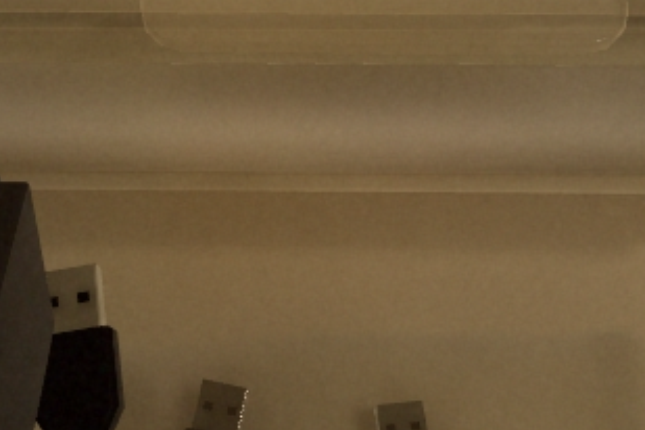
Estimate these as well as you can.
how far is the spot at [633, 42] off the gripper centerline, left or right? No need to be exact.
0.05 meters to the right
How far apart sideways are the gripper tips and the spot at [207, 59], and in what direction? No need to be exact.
0.02 meters to the left
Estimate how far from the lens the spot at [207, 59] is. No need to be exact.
0.17 meters
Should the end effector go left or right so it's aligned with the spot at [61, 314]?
Left
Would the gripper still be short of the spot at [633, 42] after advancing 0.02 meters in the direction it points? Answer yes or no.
Yes
